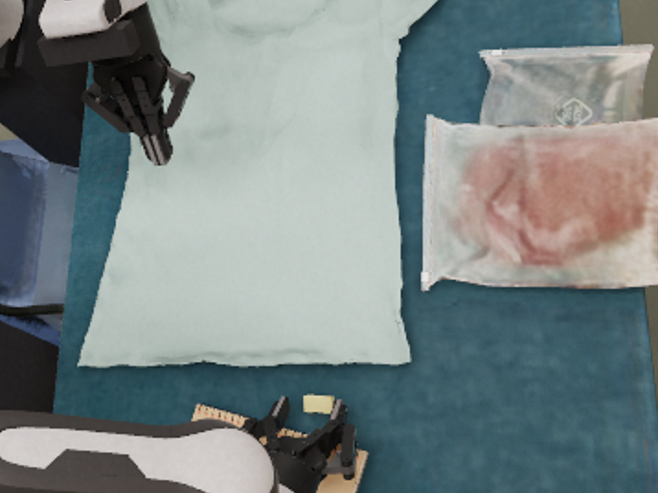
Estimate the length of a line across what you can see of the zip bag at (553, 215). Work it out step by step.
True size ≈ 17.6 cm
Opposite edges: (553, 125), (553, 286)
Size in pixels = 286 - 125 = 161 px
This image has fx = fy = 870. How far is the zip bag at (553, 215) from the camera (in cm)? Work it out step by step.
Depth = focal length × true size / size in pixels = 870 × 17.6 / 161 = 95.1 cm
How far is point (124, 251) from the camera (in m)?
1.10
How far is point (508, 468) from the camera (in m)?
0.91
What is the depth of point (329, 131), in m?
1.07
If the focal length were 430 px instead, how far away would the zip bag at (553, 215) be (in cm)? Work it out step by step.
Depth = focal length × true size / size in pixels = 430 × 17.6 / 161 = 47.0 cm
